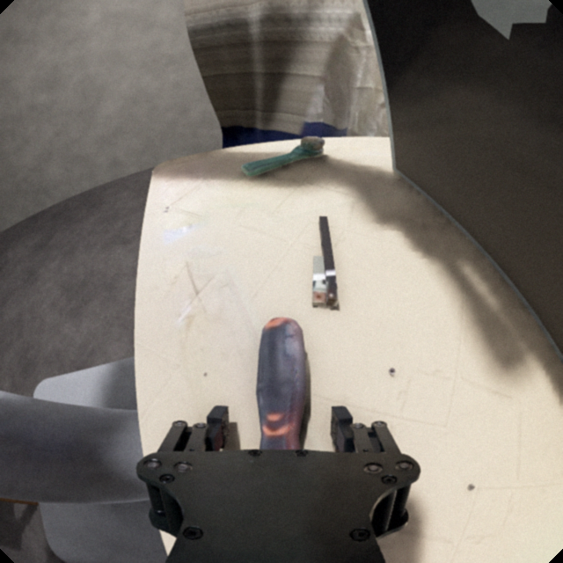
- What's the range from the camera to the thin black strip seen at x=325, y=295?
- Roughly 197 mm.
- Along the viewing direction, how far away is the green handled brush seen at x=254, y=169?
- Roughly 315 mm.
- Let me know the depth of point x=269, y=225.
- Roughly 259 mm.
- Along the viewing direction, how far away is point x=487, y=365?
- Roughly 157 mm.
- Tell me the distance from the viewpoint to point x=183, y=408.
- Roughly 146 mm.
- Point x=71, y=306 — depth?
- Roughly 928 mm.
